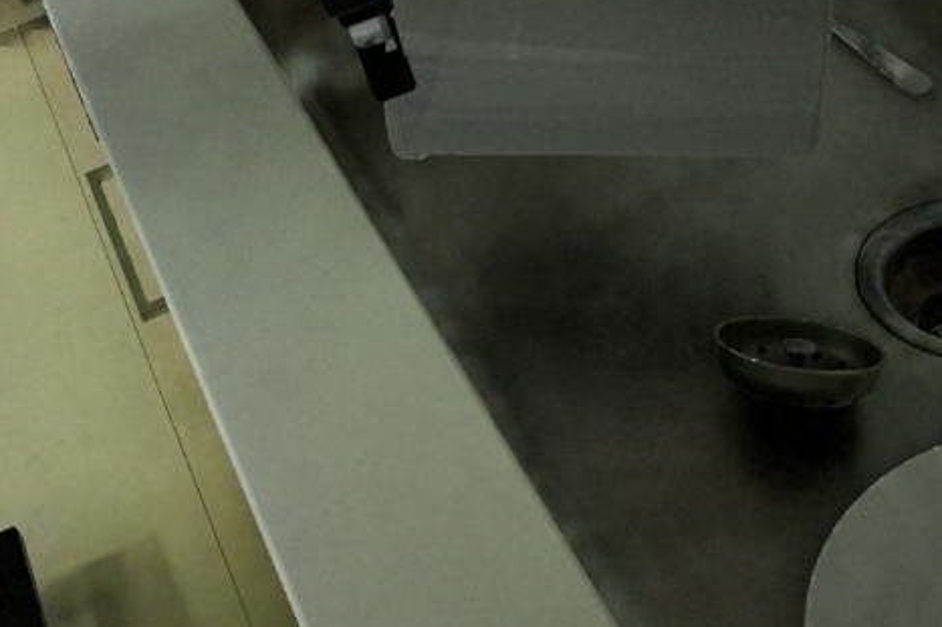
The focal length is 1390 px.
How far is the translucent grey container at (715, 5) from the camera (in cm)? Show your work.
Real size ≈ 20.1 cm
Opposite edges: (389, 15), (828, 51)
Size in pixels = √((828 - 389)² + (51 - 15)²) = 440 px
Distance from the camera = focal length · real size / size in pixels = 1390 · 20.1 / 440 = 63.5 cm
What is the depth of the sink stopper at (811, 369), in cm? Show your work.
Real size ≈ 7.1 cm
Opposite edges: (720, 369), (881, 369)
Size in pixels = 881 - 720 = 161 px
Distance from the camera = focal length · real size / size in pixels = 1390 · 7.1 / 161 = 61.3 cm
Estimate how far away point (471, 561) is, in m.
0.505
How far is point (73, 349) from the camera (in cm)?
181.9
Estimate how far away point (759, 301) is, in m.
0.735
